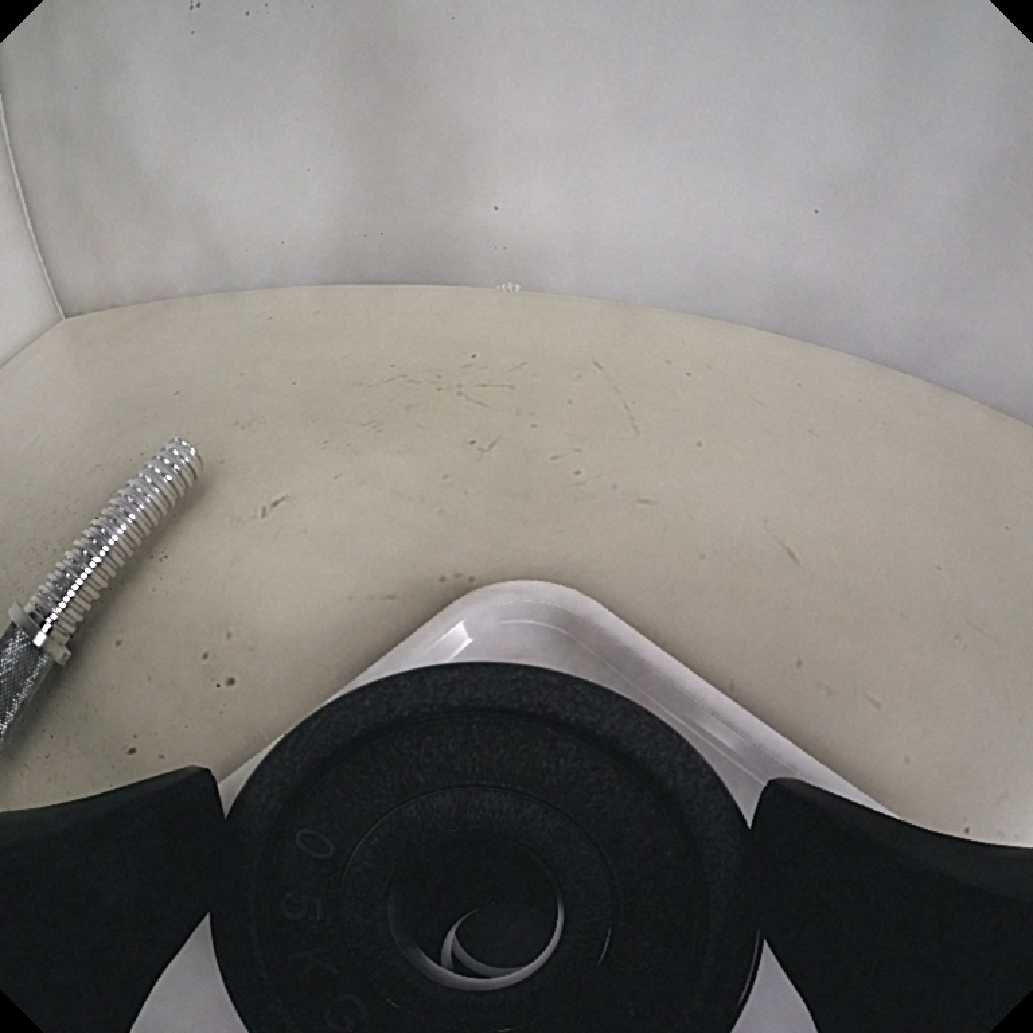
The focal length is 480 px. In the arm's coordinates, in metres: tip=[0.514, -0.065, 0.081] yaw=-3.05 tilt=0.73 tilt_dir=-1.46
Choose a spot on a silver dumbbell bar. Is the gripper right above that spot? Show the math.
Silver dumbbell bar: pixel (41, 618)
Going straight down, the gripper lands at: (488, 858)
Offset right in the picture ≈ -0.181 m
Offset up in the picture ≈ 0.049 m
Picture right, in the arm's axes = (cos(yaw), sin(yaw)) = (cos(-3.05), sin(-3.05)) = (-0.996, -0.091)
Picture up, in the arm's axes = (-sin(yaw), cos(yaw)) = (0.091, -0.996)
Move = offset right * picture right + offset up * picture up = -0.181 * (-0.996, -0.091) + 0.049 * (0.091, -0.996) = (0.185, -0.032) m
New position = tip + move = (0.514, -0.065) + (0.185, -0.032) = (0.699, -0.097) m
Distance to move = sqrt(0.185^2 + (-0.032)^2) = 0.188 m
Lined up (within 0.02 m)? 0.188 >= 0.02, so no
